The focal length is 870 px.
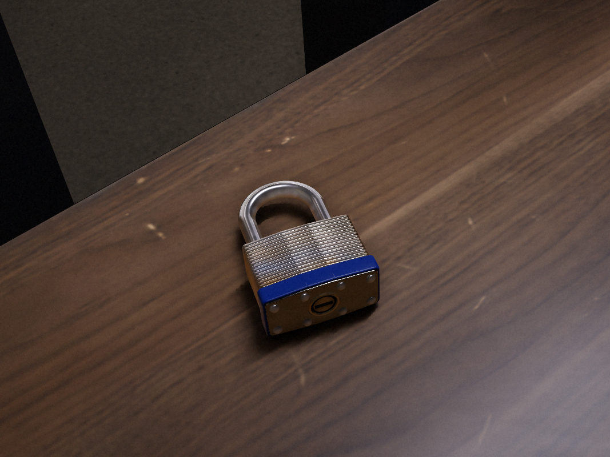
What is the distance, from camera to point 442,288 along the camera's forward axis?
0.383 m

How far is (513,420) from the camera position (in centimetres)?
34.1

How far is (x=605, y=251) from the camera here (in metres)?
0.392

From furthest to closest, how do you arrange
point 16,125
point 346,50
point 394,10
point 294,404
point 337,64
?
point 346,50
point 394,10
point 16,125
point 337,64
point 294,404

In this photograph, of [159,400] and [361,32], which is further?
[361,32]

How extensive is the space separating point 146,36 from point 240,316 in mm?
1663

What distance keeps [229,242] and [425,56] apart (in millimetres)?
166

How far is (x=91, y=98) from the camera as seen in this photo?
5.952 ft

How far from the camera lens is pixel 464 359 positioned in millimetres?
359

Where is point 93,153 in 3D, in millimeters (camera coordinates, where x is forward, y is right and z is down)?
(1705, -416, -147)

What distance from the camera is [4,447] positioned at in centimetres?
34.5

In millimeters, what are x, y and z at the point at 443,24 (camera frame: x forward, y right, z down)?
(505, 81, -118)

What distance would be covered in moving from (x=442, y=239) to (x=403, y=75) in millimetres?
118

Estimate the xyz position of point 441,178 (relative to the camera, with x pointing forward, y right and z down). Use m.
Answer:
(0.426, 0.067, -0.025)

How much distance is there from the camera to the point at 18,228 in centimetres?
71.7

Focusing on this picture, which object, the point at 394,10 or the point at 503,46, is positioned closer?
the point at 503,46

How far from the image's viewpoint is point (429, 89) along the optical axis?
1.539 ft

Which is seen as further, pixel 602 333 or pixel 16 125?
pixel 16 125

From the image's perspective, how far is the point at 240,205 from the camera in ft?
1.326

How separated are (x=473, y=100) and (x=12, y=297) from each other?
25.2 centimetres

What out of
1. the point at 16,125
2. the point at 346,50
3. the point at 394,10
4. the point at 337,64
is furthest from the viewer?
the point at 346,50

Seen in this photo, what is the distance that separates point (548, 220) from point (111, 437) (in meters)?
0.218

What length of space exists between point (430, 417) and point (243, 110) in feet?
0.667
